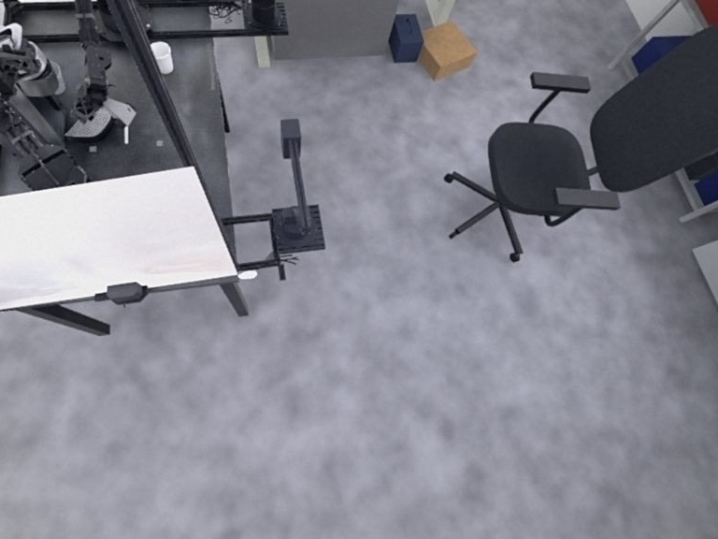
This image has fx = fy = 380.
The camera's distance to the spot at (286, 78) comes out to 7.8 feet.
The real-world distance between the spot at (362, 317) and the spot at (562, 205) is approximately 3.3 feet.
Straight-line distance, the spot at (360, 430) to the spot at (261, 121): 5.9 feet.
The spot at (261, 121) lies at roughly 7.4 feet from the camera.
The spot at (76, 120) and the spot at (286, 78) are 4.7 feet apart.
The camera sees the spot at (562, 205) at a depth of 5.2 feet.
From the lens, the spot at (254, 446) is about 5.6 feet away.
